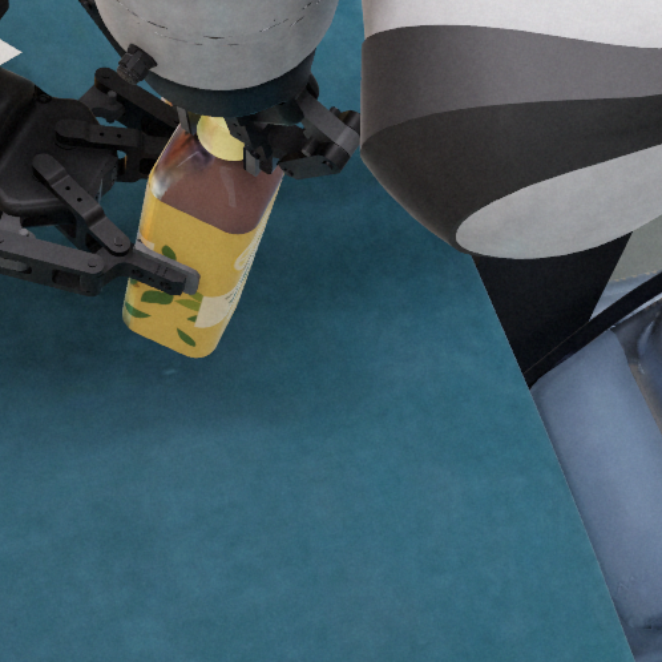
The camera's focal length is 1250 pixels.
Q: Which sits in front relative to the camera, the point at (x=43, y=535) or the point at (x=334, y=52)?
A: The point at (x=43, y=535)
Q: Which sits in front relative to the camera, the point at (x=71, y=36) or the point at (x=7, y=261)?
A: The point at (x=7, y=261)
Q: Which sits in front relative to the camera, the point at (x=142, y=246) or the point at (x=315, y=452)?
A: The point at (x=142, y=246)
Q: Guess how far the point at (x=375, y=422) is from the lens.
A: Roughly 31.9 inches
